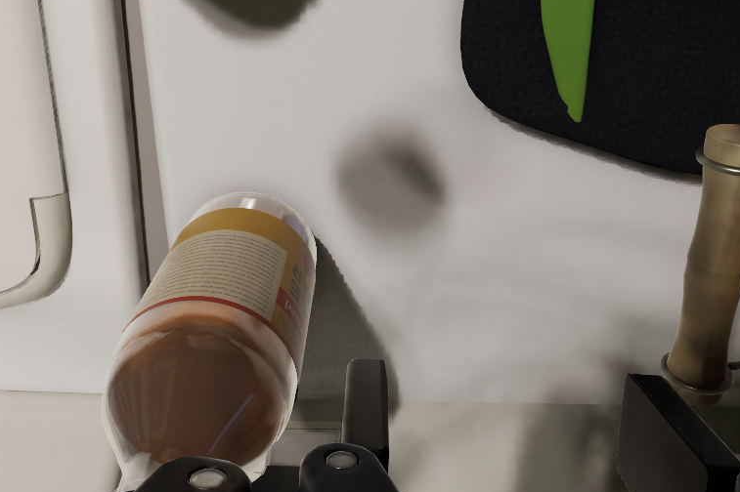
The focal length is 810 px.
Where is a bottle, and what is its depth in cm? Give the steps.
Pixel: (211, 353)
Edge pixels: (122, 336), (301, 364)
Size in pixels = √((301 - 122)² + (364 - 336)²) = 181 px
Actual size ≈ 6.3 cm
Depth = focal length × actual size / size in pixels = 810 × 6.3 / 181 = 28.2 cm
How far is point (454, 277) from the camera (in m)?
0.391
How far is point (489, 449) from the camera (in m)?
0.401
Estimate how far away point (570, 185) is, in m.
0.370
